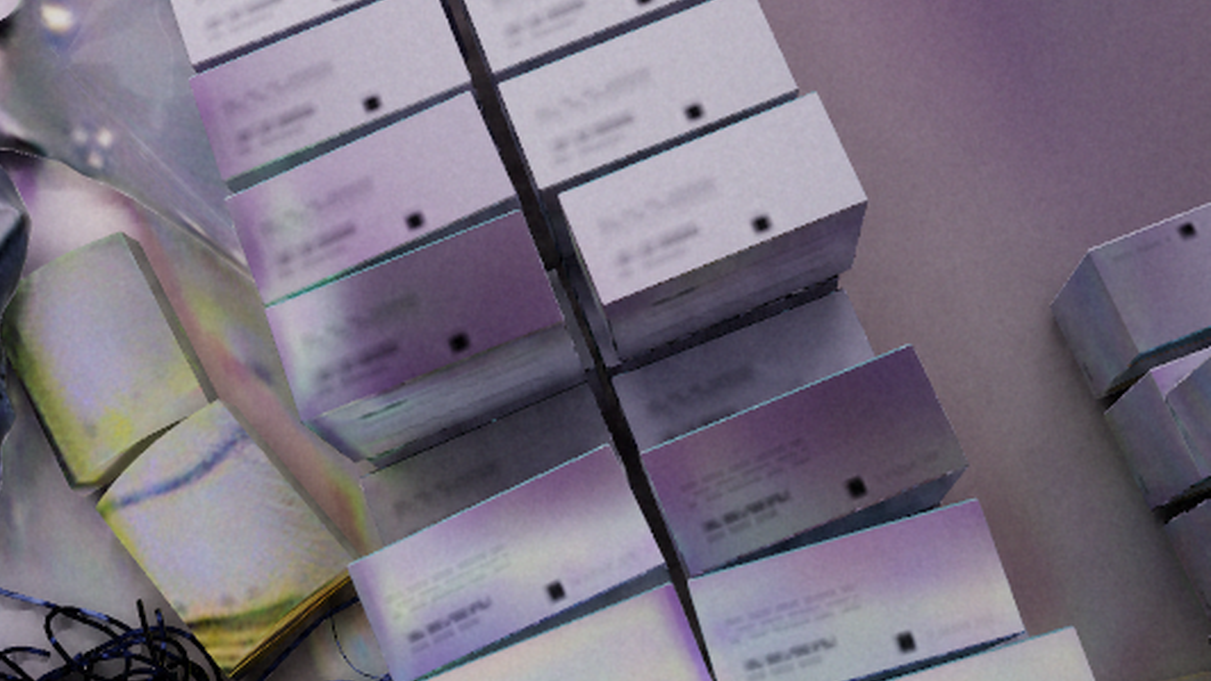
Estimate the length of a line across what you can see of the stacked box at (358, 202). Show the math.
True size ≈ 10.1 cm
Opposite edges: (242, 248), (496, 150)
Size in pixels = √((496 − 242)² + (248 − 150)²) = 272 px
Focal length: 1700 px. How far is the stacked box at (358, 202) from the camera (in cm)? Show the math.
Depth = focal length × true size ÷ size in pixels = 1700 × 10.1 ÷ 272 = 63.1 cm
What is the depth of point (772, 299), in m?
0.686
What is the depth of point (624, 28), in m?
0.641
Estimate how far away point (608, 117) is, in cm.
62.6
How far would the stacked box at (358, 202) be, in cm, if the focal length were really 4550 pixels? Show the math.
Depth = focal length × true size ÷ size in pixels = 4550 × 10.1 ÷ 272 = 169.0 cm
